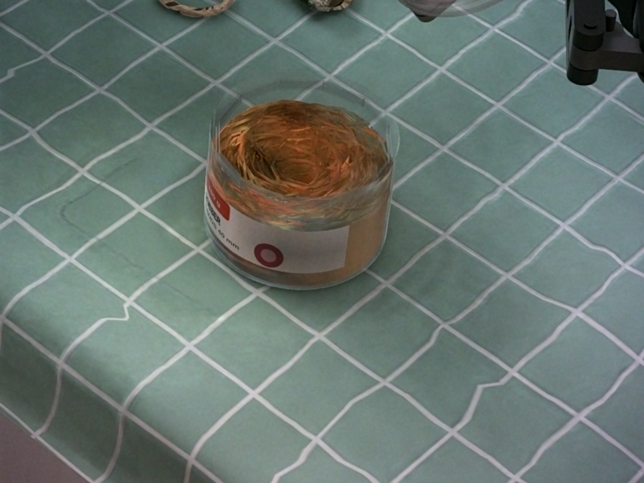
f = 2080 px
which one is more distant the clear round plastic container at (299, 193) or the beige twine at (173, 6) The beige twine.
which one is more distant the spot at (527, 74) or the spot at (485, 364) The spot at (527, 74).
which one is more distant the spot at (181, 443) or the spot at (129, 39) The spot at (129, 39).
